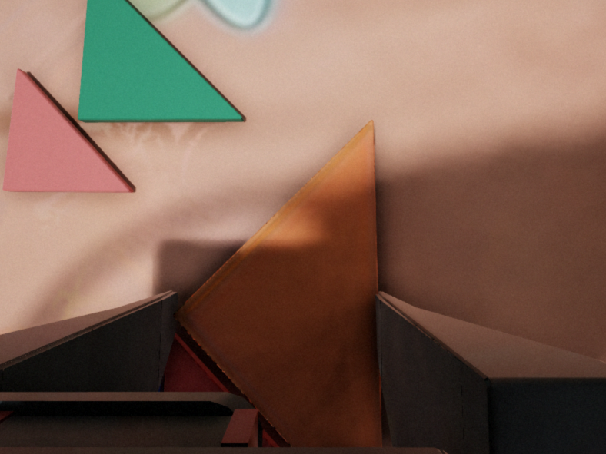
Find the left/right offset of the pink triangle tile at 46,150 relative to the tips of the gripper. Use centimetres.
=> 8 centimetres to the left
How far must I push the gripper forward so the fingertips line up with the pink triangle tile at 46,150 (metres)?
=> 0.01 metres
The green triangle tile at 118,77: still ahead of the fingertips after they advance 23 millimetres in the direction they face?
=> Nope
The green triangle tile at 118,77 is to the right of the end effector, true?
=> Nope
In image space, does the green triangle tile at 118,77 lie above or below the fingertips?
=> Above
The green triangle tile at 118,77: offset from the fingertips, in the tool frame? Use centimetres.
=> 6 centimetres to the left / 9 centimetres up / 1 centimetre forward
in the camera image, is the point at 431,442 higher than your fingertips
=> Nope
